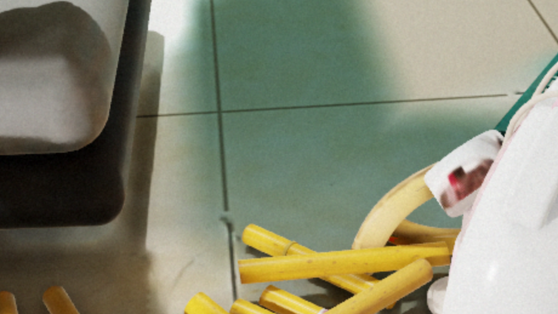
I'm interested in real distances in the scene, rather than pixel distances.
* **the spot at column 68, row 44–the spot at column 4, row 204 distance:** 14.3 centimeters
* **distance from camera to the spot at column 108, row 10:** 90.1 centimeters
* **range to the spot at column 7, row 17:** 85.4 centimeters
* **3D dist the spot at column 74, row 137 to the spot at column 89, row 11:** 13.0 centimeters
* **the spot at column 68, row 44 camera distance:** 81.5 centimeters
* **the spot at column 74, row 137 range from camera:** 80.7 centimeters
* **the spot at column 4, row 204 observed depth:** 82.6 centimeters
